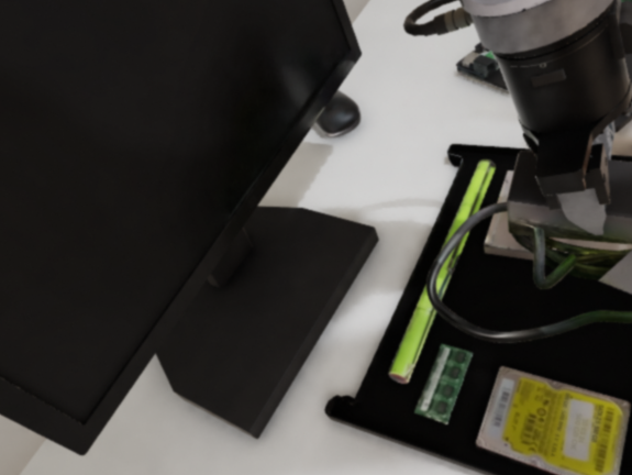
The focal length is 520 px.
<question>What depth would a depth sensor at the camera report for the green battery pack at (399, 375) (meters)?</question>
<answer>0.422</answer>
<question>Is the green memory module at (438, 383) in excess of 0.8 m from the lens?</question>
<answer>No</answer>
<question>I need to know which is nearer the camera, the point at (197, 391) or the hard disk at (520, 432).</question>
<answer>hard disk at (520, 432)</answer>
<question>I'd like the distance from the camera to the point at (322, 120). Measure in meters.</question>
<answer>0.690</answer>
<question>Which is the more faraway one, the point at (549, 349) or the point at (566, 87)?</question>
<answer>point at (549, 349)</answer>
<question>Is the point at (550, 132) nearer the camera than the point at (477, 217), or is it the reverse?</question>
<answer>point at (550, 132)</answer>
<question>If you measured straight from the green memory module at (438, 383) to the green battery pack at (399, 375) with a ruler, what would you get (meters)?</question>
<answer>0.033</answer>
